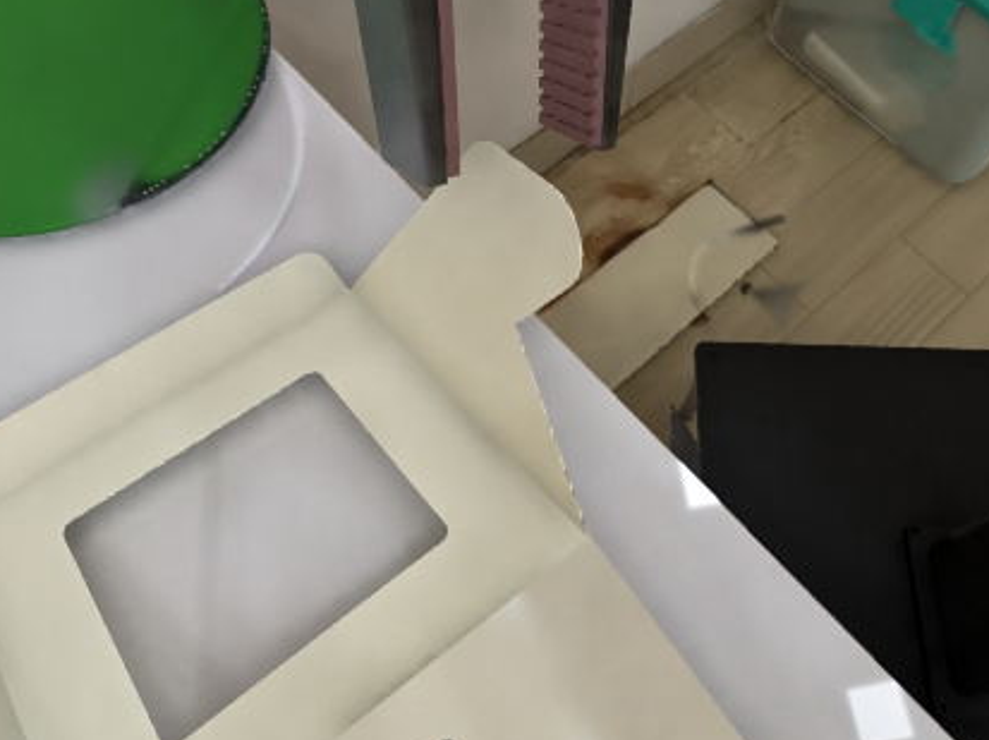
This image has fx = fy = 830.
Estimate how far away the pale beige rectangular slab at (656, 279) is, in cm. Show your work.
Physical size ≈ 15.2 cm
Opposite edges: (630, 249), (693, 320)
Apparent size = √((693 − 630)² + (320 − 249)²) = 95 px
Depth = focal length × physical size ÷ apparent size = 830 × 15.2 ÷ 95 = 132.8 cm
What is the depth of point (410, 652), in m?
0.192
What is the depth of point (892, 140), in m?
1.433
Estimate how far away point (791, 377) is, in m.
0.871
